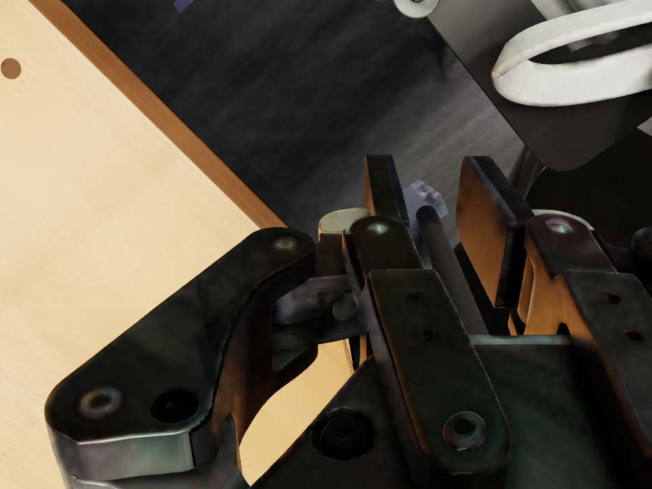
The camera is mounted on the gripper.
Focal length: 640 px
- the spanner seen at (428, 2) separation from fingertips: 0.114 m.
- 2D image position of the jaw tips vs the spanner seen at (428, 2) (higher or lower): Lower.
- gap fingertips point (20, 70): 0.174 m.
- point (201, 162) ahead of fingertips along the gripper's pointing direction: 0.099 m.
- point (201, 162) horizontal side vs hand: Left.
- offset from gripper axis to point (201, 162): Left by 0.074 m, down by 0.033 m.
